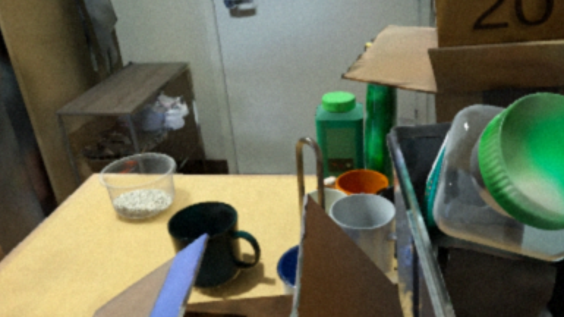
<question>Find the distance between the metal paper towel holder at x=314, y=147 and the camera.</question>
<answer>18.2 in</answer>
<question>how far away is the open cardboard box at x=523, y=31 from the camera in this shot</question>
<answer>20.7 in</answer>
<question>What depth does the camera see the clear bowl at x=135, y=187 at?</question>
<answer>36.4 in</answer>
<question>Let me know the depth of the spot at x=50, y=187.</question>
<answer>81.3 in</answer>
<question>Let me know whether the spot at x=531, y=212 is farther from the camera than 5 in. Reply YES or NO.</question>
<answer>YES</answer>
